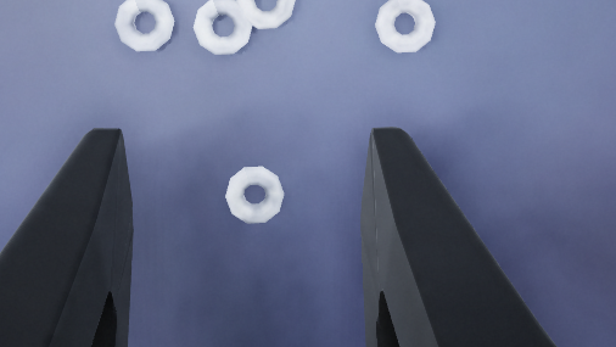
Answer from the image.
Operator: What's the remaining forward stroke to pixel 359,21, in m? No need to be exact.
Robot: roughly 0.02 m
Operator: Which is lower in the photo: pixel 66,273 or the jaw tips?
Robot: pixel 66,273
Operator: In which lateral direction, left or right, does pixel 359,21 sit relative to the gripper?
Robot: right
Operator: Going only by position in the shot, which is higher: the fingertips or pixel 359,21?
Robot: pixel 359,21
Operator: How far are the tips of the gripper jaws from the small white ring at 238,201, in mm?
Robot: roughly 14 mm
